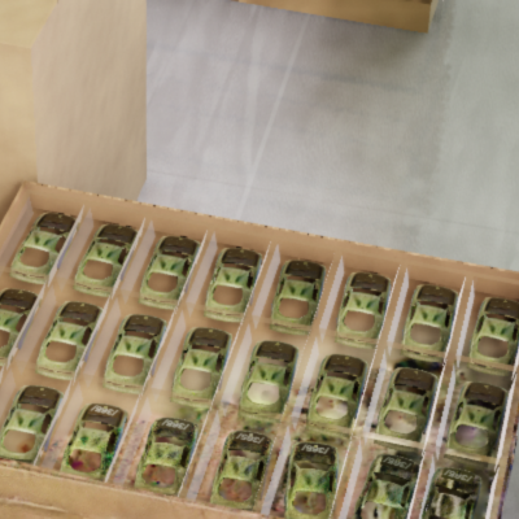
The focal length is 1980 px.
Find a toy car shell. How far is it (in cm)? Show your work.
Position in the image: (461, 478)
Edges: (428, 491), (477, 501)
Size in pixels = √((477 - 428)² + (501 - 491)²) = 50 px
Real size ≈ 5.2 cm
Depth = focal length × real size / size in pixels = 1980 × 5.2 / 50 = 205.9 cm
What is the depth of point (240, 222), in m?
2.384
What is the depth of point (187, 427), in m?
2.163
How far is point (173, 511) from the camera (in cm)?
207.0
